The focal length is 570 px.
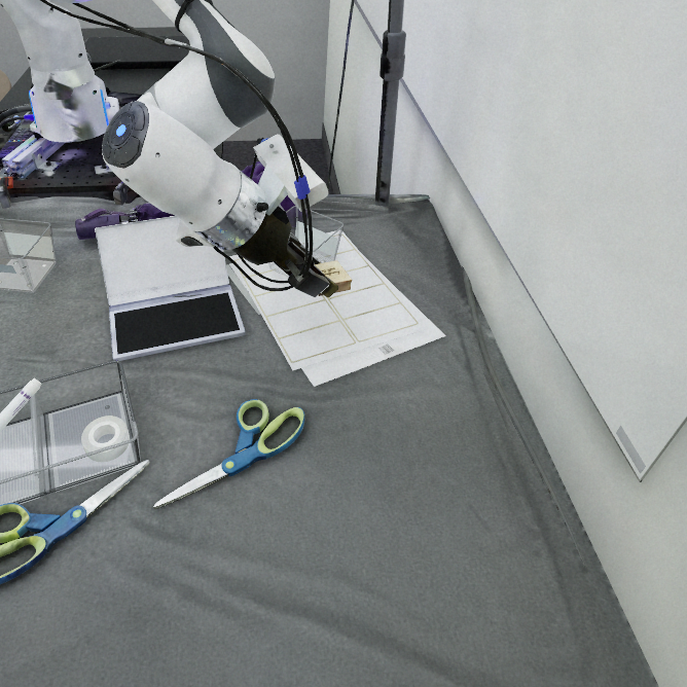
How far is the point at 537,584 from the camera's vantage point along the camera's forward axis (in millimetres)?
629

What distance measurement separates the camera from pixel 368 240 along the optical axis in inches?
40.29

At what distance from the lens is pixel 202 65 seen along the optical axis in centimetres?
54.7

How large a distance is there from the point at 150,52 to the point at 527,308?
1.45m

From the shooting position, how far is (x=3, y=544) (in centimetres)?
58.7

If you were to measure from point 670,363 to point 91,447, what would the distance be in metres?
0.60

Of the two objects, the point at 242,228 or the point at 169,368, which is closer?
the point at 242,228

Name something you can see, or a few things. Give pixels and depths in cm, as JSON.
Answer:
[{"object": "clear box", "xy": [33, 254], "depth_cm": 82.9}]

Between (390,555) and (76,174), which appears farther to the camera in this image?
(76,174)

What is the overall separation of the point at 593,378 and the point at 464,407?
18.9cm

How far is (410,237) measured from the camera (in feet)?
3.41

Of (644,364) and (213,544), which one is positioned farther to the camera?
(213,544)

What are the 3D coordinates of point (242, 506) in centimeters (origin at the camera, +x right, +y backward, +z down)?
(-11.6, -65.5, 17.9)

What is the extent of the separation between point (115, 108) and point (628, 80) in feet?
3.43

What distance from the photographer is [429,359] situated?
83.1 centimetres

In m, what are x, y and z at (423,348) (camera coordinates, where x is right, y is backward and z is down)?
(0.113, -0.846, 0.002)

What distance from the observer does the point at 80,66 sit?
1002 millimetres

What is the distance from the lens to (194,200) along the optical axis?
0.56 meters
